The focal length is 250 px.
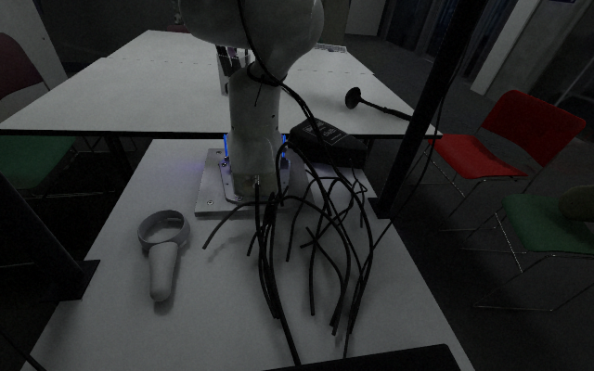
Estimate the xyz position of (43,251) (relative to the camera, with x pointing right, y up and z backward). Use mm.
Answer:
(-345, -90, -336)

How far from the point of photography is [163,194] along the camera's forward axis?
57.1 cm

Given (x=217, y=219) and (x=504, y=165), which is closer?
(x=217, y=219)

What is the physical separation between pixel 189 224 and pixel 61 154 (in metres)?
1.094

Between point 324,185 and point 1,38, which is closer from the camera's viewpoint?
point 324,185

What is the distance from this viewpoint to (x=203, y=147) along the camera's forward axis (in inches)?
28.90

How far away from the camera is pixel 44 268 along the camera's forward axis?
13.85 inches

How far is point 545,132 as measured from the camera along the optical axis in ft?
4.396

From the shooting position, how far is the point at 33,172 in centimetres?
100.7

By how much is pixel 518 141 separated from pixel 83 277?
2050 mm

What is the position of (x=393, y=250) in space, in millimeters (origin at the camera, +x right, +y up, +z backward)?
(197, -134, -508)

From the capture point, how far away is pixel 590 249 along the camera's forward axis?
953 millimetres

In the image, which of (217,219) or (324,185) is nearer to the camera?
(217,219)

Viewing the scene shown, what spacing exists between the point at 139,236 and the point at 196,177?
212mm

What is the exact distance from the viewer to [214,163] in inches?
25.69

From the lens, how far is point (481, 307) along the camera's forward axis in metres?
1.224

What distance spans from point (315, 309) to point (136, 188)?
47.9 cm
